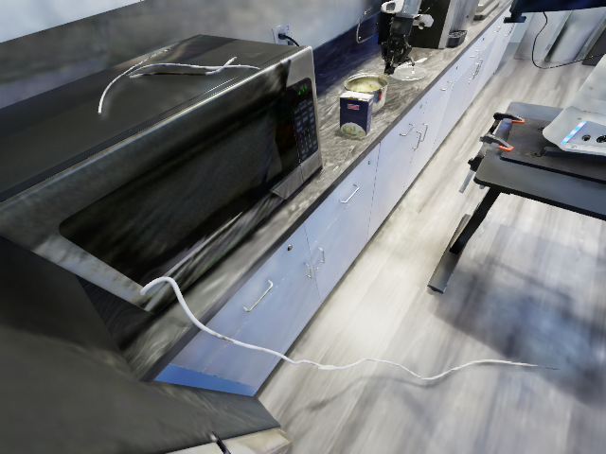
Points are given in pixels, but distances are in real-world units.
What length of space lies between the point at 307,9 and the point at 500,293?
1.760m

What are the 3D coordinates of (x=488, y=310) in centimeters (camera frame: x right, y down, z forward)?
(98.3, 44.5, 125.1)

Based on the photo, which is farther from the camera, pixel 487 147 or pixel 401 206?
pixel 401 206

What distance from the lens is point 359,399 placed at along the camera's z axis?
43.11 inches

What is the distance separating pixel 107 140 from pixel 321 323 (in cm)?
124.5

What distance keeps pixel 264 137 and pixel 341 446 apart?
1.260 meters

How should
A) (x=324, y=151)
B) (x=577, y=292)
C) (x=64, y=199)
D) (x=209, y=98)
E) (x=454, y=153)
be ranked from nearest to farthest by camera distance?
(x=64, y=199)
(x=209, y=98)
(x=324, y=151)
(x=577, y=292)
(x=454, y=153)

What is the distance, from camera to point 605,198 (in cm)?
68.1

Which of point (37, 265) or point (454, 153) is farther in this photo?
point (454, 153)

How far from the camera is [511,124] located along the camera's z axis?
948 mm

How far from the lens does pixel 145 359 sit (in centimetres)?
49.1

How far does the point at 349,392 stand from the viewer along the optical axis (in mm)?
1117

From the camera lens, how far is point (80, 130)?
0.394 m

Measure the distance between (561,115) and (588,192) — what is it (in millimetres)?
260

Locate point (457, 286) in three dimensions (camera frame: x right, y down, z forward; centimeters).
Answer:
(88.7, 33.9, 135.1)

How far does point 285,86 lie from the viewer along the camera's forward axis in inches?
20.47

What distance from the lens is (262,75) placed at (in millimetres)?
466
